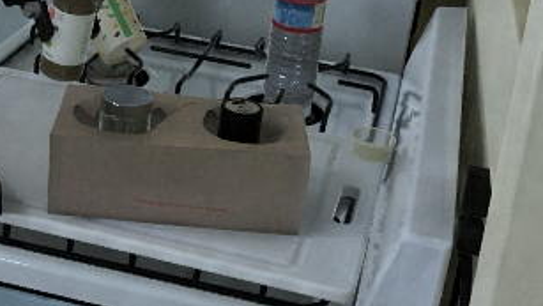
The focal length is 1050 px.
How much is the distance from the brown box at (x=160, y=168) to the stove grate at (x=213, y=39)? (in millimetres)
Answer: 513 millimeters.
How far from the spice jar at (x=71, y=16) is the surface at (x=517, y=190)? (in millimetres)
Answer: 559 millimeters.
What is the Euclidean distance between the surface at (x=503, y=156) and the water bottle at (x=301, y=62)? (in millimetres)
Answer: 621 millimeters.
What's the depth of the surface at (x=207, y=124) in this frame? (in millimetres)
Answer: 965 millimeters.
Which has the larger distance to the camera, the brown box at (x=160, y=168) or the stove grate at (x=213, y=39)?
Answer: The stove grate.
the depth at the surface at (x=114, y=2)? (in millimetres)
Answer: 1269 millimeters.
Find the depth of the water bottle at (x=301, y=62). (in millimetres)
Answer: 1245 millimeters.
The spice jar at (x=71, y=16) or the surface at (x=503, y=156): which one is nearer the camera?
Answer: The surface at (x=503, y=156).
